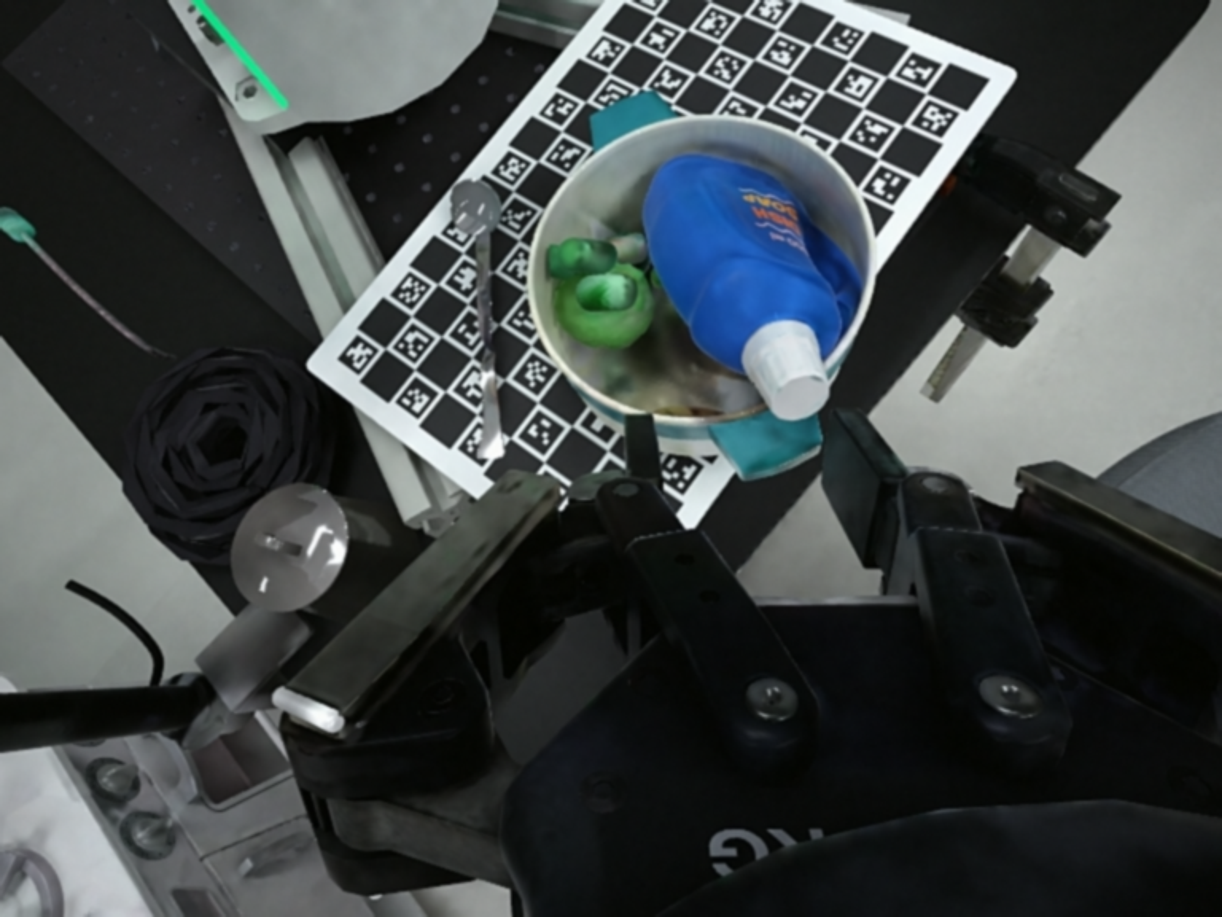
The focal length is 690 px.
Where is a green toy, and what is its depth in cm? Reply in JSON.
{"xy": [589, 269], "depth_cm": 26.6}
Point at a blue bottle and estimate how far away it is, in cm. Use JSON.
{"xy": [743, 277], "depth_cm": 21.9}
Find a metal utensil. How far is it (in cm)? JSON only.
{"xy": [474, 199], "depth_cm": 33.4}
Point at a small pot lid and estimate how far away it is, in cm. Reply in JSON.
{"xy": [295, 521], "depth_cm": 29.8}
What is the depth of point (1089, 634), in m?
0.120
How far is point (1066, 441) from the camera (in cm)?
105.8
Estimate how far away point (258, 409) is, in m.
0.370
